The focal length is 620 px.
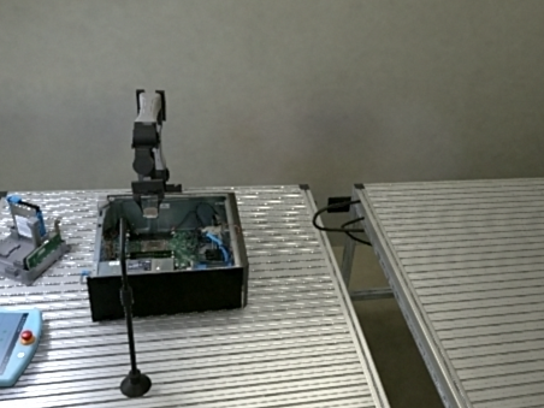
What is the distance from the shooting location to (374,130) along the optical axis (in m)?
3.061

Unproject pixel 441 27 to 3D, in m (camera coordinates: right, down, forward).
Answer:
(0.772, -0.809, 2.799)

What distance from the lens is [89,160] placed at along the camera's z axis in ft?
9.602

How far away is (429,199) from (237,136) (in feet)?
3.163

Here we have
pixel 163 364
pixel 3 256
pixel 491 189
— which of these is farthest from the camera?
pixel 491 189

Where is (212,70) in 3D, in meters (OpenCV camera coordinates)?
(-0.255, -0.582, 2.764)

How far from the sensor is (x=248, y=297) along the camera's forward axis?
199.6 cm

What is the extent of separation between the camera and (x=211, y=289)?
1.881 meters

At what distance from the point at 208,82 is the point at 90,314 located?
1.264 meters

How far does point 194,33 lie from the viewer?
104.68 inches

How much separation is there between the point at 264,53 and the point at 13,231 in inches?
49.60

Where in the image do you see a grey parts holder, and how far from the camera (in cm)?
[12,258], 209.2 cm

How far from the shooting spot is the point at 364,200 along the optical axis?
8.185 ft

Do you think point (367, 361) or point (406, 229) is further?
point (406, 229)

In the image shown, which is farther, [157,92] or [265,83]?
[265,83]

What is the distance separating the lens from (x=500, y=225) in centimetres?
240.7

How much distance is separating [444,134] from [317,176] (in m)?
0.690

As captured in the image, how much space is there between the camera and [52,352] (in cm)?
178.3
